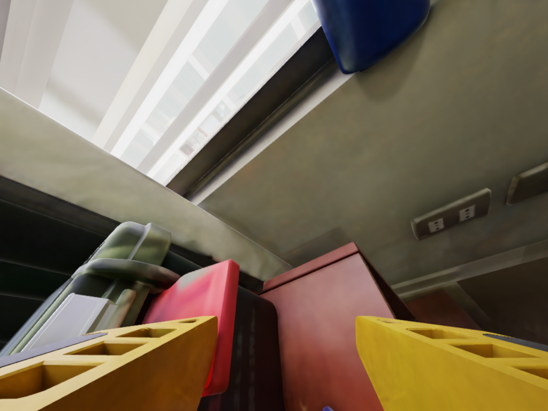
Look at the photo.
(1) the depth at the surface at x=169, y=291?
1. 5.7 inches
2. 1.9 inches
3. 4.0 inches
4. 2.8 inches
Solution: 3.
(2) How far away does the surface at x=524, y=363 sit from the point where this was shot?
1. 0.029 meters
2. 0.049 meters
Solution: 1.
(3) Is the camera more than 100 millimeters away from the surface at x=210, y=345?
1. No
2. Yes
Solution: 1.
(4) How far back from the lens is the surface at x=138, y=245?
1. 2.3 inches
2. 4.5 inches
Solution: 2.
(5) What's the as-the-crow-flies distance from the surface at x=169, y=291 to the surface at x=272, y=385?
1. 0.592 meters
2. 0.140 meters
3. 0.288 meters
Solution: 2.
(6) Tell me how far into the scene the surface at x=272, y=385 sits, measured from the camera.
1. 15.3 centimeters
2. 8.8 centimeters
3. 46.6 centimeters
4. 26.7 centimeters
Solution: 1.
